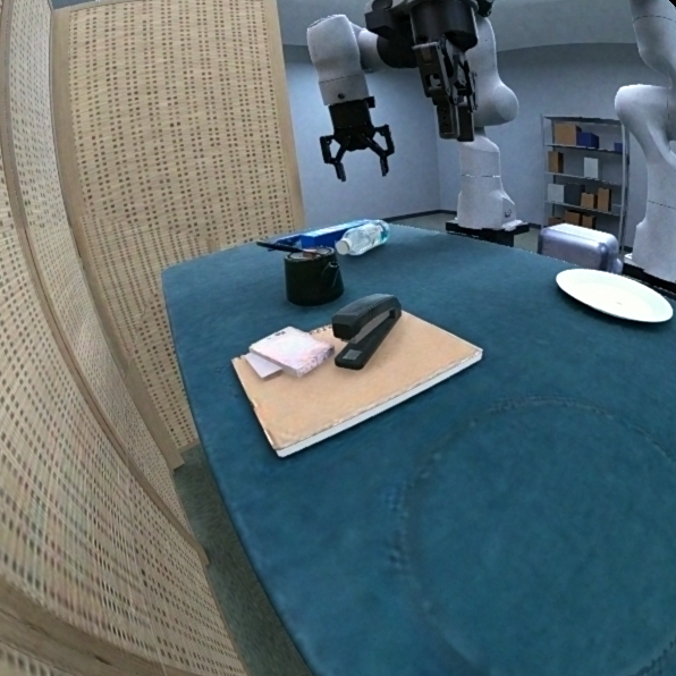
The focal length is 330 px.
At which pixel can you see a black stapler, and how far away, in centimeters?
[363,321], 28.9 centimeters

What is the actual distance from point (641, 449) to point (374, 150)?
2.018ft

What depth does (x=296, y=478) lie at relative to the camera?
8.22 inches

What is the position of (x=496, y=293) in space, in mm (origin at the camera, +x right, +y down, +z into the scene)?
(233, -66, 446)

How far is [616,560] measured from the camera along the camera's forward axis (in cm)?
10.9

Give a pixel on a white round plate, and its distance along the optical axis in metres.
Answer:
[598, 293], 0.414 metres

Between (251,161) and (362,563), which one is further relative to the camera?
(251,161)

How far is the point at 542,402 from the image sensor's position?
239mm

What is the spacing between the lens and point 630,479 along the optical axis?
0.15 m

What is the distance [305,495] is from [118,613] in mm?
341

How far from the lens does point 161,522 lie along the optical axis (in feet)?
1.97

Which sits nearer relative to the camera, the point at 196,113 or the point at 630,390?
the point at 630,390

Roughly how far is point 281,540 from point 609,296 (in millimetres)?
552

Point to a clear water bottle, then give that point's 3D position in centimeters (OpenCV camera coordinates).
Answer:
(358,235), at (4.3, -20.9, 65.3)

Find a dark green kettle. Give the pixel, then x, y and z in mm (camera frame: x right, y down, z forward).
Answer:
(307, 281), at (-41, -77, 447)

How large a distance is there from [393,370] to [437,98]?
28.0cm

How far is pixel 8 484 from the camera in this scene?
17.9 centimetres

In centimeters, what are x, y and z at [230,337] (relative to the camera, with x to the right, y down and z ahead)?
(-13.7, -0.1, 40.9)

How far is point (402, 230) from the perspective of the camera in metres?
0.90

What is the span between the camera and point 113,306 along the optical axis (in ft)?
2.81

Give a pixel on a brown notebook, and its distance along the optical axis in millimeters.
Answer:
(424, 349), 316 millimeters

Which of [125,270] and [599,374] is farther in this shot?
[125,270]
